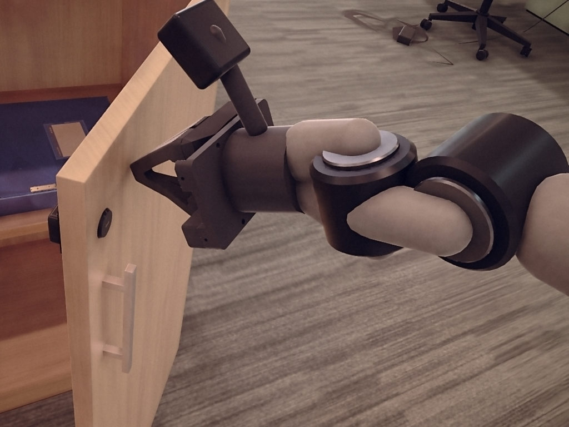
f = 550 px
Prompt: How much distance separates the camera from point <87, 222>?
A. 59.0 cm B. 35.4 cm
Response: B

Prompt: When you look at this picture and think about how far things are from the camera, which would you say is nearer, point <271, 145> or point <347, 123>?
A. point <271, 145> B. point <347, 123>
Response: B

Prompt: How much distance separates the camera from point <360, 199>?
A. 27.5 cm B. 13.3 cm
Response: A

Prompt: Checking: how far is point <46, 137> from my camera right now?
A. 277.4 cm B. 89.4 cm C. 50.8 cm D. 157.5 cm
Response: B

